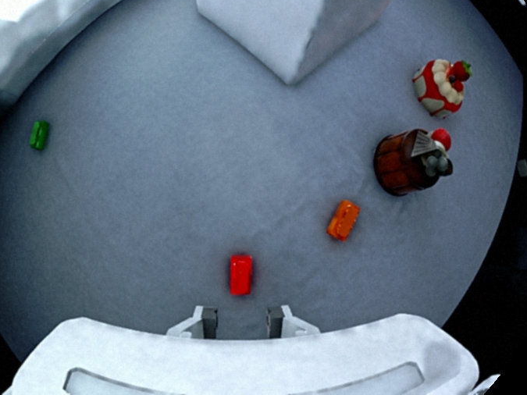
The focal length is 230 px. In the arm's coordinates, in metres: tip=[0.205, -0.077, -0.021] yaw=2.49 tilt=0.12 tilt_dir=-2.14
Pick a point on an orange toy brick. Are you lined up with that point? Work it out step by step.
Orange toy brick: pixel (340, 223)
Where the gripper would land: (241, 295)
Offset right in the image ≈ 0.079 m
Offset up in the image ≈ 0.061 m
Image right, in the arm's axes = (cos(yaw), sin(yaw)) = (cos(2.49), sin(2.49)) = (-0.795, 0.606)
Image up, in the arm's axes = (-sin(yaw), cos(yaw)) = (-0.606, -0.795)
Move = offset right × image right + offset up × image up = 0.079 × (-0.795, 0.606) + 0.061 × (-0.606, -0.795) = (-0.100, -0.001) m
New position = tip + move = (0.205, -0.077) + (-0.100, -0.001) = (0.105, -0.078) m
Distance to move = √((-0.100)² + (-0.001)²) = 0.100 m
Lined up (within 0.02 m)? 0.100 ≥ 0.02, so no
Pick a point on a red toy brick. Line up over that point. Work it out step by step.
Red toy brick: pixel (244, 280)
Where the gripper would land: (241, 295)
Offset right in the image ≈ 0.002 m
Offset up in the image ≈ 0.019 m
Image right, in the arm's axes = (cos(yaw), sin(yaw)) = (cos(2.49), sin(2.49)) = (-0.795, 0.606)
Image up, in the arm's axes = (-sin(yaw), cos(yaw)) = (-0.606, -0.795)
Move = offset right × image right + offset up × image up = 0.002 × (-0.795, 0.606) + 0.019 × (-0.606, -0.795) = (-0.013, -0.014) m
New position = tip + move = (0.205, -0.077) + (-0.013, -0.014) = (0.192, -0.091) m
Distance to move = √((-0.013)² + (-0.014)²) = 0.019 m
Lined up before the move (within 0.02 m)? 0.019 < 0.02, so yes
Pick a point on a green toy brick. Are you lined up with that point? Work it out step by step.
Green toy brick: pixel (37, 141)
Where the gripper would land: (241, 295)
Offset right in the image ≈ -0.225 m
Offset up in the image ≈ 0.137 m
Image right, in the arm's axes = (cos(yaw), sin(yaw)) = (cos(2.49), sin(2.49)) = (-0.795, 0.606)
Image up, in the arm's axes = (-sin(yaw), cos(yaw)) = (-0.606, -0.795)
Move = offset right × image right + offset up × image up = -0.225 × (-0.795, 0.606) + 0.137 × (-0.606, -0.795) = (0.096, -0.245) m
New position = tip + move = (0.205, -0.077) + (0.096, -0.245) = (0.301, -0.322) m
Distance to move = √(0.096² + (-0.245)²) = 0.263 m
Lined up (within 0.02 m)? 0.263 ≥ 0.02, so no
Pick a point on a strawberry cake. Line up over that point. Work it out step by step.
Strawberry cake: pixel (436, 98)
Where the gripper would land: (241, 295)
Offset right in the image ≈ 0.211 m
Offset up in the image ≈ 0.181 m
Image right, in the arm's axes = (cos(yaw), sin(yaw)) = (cos(2.49), sin(2.49)) = (-0.795, 0.606)
Image up, in the arm's axes = (-sin(yaw), cos(yaw)) = (-0.606, -0.795)
Move = offset right × image right + offset up × image up = 0.211 × (-0.795, 0.606) + 0.181 × (-0.606, -0.795) = (-0.277, -0.016) m
New position = tip + move = (0.205, -0.077) + (-0.277, -0.016) = (-0.072, -0.093) m
Distance to move = √((-0.277)² + (-0.016)²) = 0.277 m
Lined up before the move (within 0.02 m)? 0.277 ≥ 0.02, so no
